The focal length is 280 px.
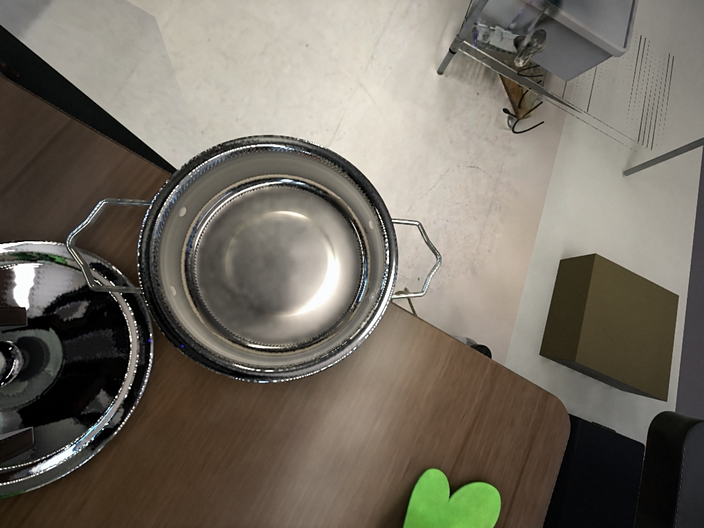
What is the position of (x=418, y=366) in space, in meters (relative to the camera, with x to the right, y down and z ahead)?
(0.035, 0.054, 0.146)

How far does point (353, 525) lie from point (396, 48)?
1.319 metres

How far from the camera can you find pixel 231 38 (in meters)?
0.916

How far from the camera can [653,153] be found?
49.37 inches

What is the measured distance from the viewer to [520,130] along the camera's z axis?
3.650 ft

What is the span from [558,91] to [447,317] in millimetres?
1107

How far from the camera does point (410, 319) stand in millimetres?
149

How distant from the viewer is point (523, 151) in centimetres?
109.9

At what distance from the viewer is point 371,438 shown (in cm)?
13.6

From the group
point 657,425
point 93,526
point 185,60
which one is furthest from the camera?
point 185,60

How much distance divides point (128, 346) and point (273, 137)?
11.0 centimetres

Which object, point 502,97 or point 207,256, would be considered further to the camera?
point 502,97

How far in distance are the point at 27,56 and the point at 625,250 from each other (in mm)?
1628

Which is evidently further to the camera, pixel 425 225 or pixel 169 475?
pixel 425 225

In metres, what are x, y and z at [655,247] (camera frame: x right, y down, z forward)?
(1.272, -0.068, 1.167)

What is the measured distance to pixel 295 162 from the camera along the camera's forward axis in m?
0.129

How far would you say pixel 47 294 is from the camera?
117 mm
